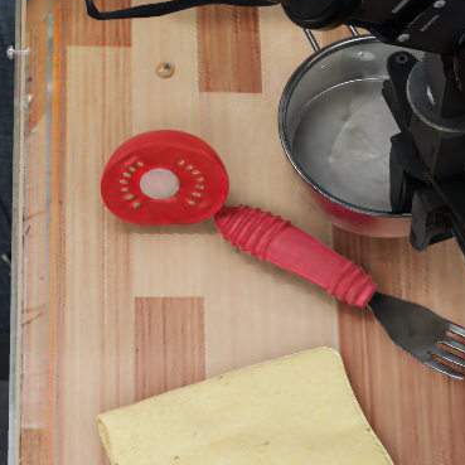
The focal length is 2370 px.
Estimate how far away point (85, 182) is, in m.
1.098
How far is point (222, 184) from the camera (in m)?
1.071
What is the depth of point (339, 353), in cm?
106.5
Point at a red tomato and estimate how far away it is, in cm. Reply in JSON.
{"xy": [149, 184], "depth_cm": 106.8}
